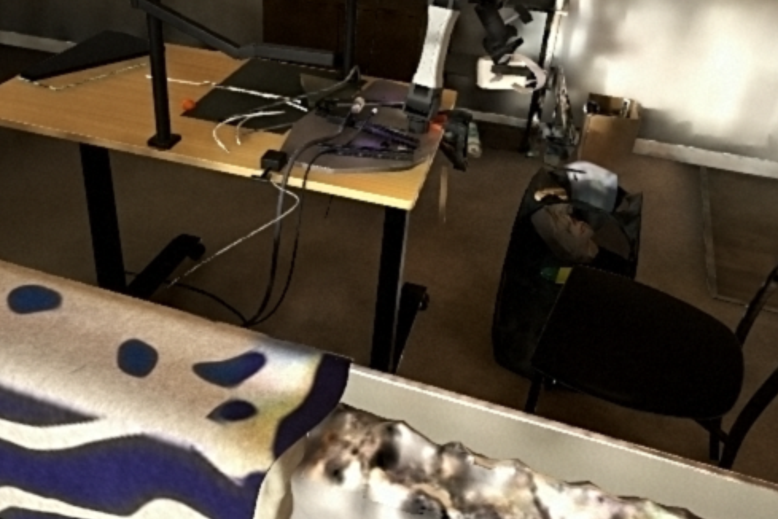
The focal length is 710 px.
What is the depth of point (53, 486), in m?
1.103
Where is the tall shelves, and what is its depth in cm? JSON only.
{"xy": [508, 132], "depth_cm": 373.4}
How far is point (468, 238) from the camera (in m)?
2.920
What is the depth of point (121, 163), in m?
3.313
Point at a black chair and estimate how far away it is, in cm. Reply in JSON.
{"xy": [649, 343], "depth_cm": 169.8}
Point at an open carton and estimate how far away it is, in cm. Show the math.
Pixel: (611, 148)
Edges: (580, 128), (636, 138)
Size in the image = √((636 − 580)² + (138 − 128)²) = 57 px
Real size ≈ 26.4 cm
Distance from the camera = focal length × real size ÷ size in the image = 710 × 26.4 ÷ 57 = 328.8 cm
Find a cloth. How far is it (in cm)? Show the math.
Pixel: (602, 190)
Edges: (568, 175), (617, 193)
Size in the image = √((617 − 568)² + (193 − 175)²) = 52 px
Real size ≈ 15.9 cm
Distance from the camera = focal length × real size ÷ size in the image = 710 × 15.9 ÷ 52 = 217.1 cm
